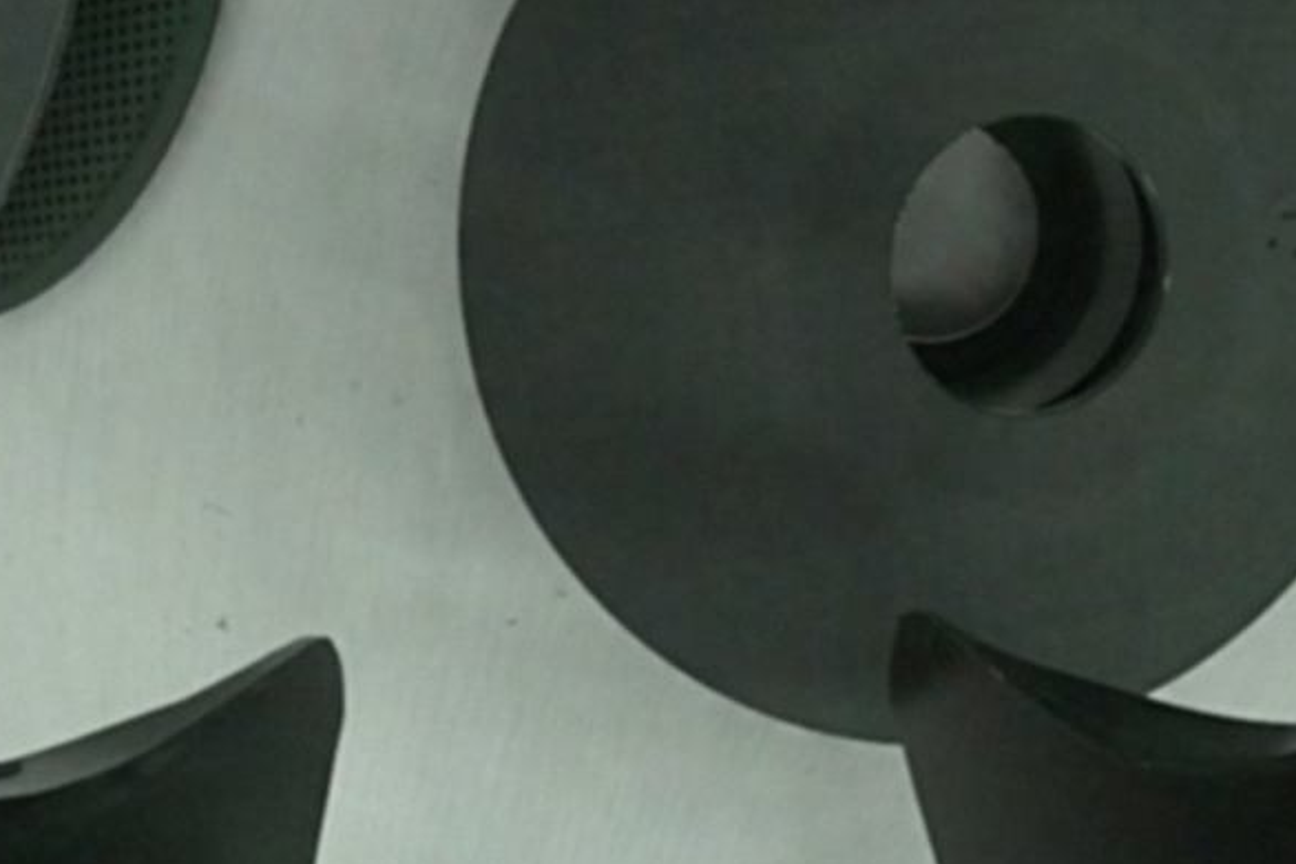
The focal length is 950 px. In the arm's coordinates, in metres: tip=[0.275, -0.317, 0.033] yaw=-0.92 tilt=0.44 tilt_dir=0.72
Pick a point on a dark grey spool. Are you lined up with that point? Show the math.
Dark grey spool: at (1248, 272)
Spot straight below the gripper: (618, 536)
Gap right in the picture: about 0.121 m
Gap up in the picture: about 0.049 m
Picture right, in the arm's axes = (cos(yaw), sin(yaw)) = (cos(-0.92), sin(-0.92)) = (0.606, -0.796)
Picture up, in the arm's axes = (-sin(yaw), cos(yaw)) = (0.796, 0.606)
Move = gap right * picture right + gap up * picture up = 0.121 * (0.606, -0.796) + 0.049 * (0.796, 0.606) = (0.112, -0.067) m
Target = tip + move = (0.275, -0.317) + (0.112, -0.067) = (0.387, -0.384) m
Distance to move = sqrt(0.112^2 + (-0.067)^2) = 0.131 m
Lined up (within 0.02 m)? 0.131 >= 0.02, so no
